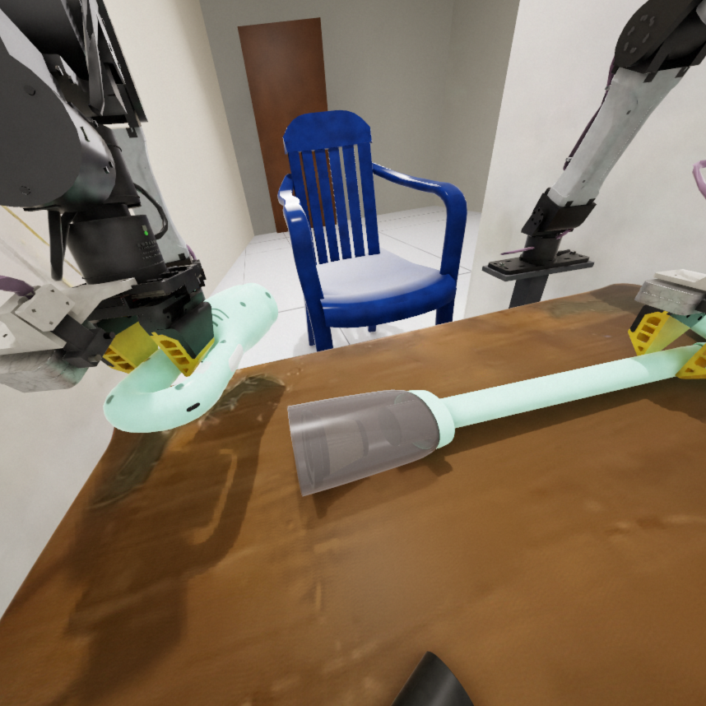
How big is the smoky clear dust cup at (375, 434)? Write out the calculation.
Actual size ≈ 15.1 cm
Opposite edges: (293, 451), (452, 420)
Apparent size = √((452 - 293)² + (451 - 420)²) = 162 px
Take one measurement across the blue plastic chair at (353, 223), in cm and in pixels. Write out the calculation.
Actual size ≈ 41.5 cm
Opposite edges: (289, 237), (465, 200)
Apparent size = √((465 - 289)² + (237 - 200)²) = 180 px
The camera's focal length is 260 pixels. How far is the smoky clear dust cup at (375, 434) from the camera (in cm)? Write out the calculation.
Depth = focal length · actual size / apparent size = 260 · 15.1 / 162 = 24.2 cm
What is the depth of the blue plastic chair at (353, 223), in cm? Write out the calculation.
Depth = focal length · actual size / apparent size = 260 · 41.5 / 180 = 59.9 cm
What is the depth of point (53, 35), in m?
0.15
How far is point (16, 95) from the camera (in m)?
0.10
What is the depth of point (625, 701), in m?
0.15
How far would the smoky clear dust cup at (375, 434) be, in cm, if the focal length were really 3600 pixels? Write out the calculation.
Depth = focal length · actual size / apparent size = 3600 · 15.1 / 162 = 335.6 cm
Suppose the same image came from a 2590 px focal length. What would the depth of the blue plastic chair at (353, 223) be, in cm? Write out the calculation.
Depth = focal length · actual size / apparent size = 2590 · 41.5 / 180 = 597.1 cm
